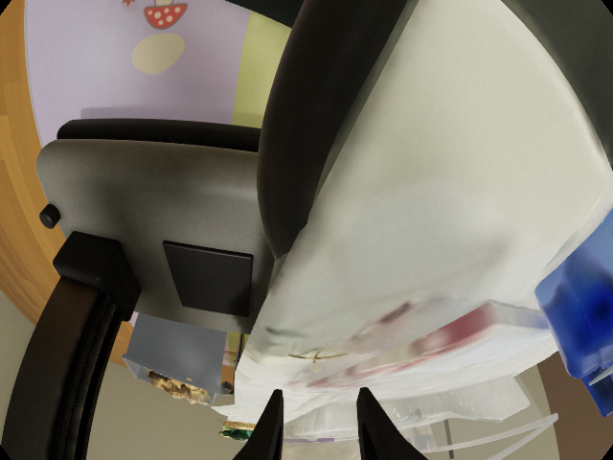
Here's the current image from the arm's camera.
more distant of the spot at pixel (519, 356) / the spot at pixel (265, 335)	the spot at pixel (519, 356)
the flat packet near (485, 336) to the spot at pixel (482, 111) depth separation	1.8 inches
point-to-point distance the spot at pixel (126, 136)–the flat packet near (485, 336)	19.0 inches
